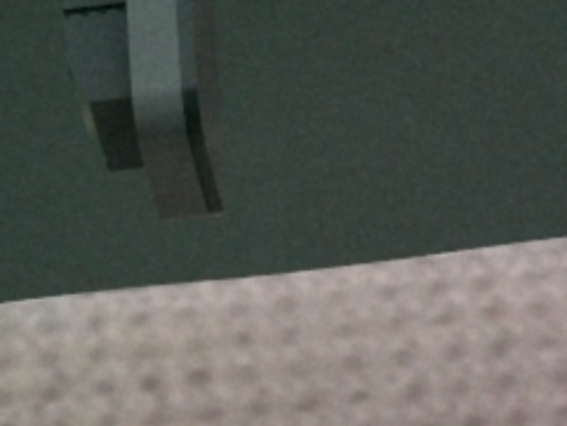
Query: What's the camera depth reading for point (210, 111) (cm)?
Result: Around 54.5 centimeters.
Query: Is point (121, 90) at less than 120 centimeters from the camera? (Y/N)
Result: Y.
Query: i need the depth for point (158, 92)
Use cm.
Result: Around 53.4 centimeters.
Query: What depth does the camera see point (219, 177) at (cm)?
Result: Around 54.7 centimeters.
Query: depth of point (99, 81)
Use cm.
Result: Around 54.0 centimeters.
